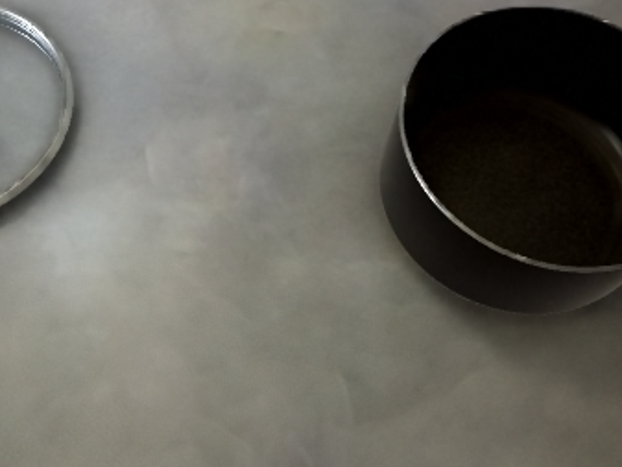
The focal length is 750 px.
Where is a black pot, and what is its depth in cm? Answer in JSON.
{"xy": [541, 120], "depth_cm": 48.2}
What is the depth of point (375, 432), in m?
0.404
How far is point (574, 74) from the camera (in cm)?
46.1
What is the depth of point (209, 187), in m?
0.466
